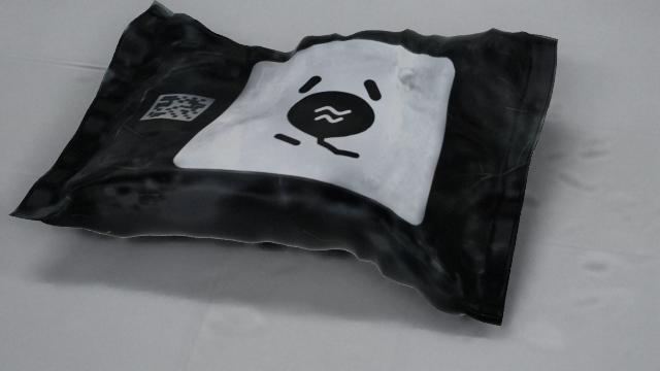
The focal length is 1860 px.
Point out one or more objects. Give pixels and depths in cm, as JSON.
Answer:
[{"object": "black packet", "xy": [347, 174], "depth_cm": 44.6}]

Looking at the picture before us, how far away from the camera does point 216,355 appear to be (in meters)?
0.442

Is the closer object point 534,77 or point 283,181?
point 283,181

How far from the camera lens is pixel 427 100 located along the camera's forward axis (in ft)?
1.544

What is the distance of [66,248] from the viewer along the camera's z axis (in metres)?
0.471

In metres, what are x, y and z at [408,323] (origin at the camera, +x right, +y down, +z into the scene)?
(0.019, 0.033, 0.449)

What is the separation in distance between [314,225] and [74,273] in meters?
0.064

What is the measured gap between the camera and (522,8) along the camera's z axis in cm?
54.4

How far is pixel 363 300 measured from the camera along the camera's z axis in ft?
1.493

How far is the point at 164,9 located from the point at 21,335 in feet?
0.372

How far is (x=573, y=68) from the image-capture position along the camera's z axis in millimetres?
522

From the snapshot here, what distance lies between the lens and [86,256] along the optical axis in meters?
0.469

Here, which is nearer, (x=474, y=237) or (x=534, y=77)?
(x=474, y=237)

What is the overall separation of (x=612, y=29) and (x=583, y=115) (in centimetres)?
4.1

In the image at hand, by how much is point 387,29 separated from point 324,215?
0.361ft

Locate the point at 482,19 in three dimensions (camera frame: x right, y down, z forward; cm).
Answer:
(4.4, -4.8, 54.1)

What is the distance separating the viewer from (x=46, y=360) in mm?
442

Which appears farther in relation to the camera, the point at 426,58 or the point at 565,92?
the point at 565,92
